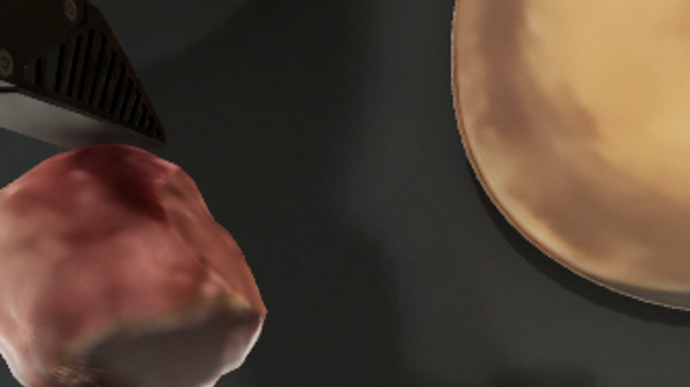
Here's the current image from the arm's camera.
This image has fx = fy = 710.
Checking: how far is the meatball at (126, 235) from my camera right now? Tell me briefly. I'd estimate 162 mm.
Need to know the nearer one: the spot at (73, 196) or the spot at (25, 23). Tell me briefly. The spot at (25, 23) is closer to the camera.
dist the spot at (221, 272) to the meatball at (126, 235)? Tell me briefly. About 26 mm apart.
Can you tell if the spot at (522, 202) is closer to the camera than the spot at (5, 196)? Nope
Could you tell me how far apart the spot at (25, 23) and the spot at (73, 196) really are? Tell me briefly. They're about 42 mm apart.
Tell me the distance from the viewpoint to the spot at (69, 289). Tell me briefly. Maybe 157 mm.
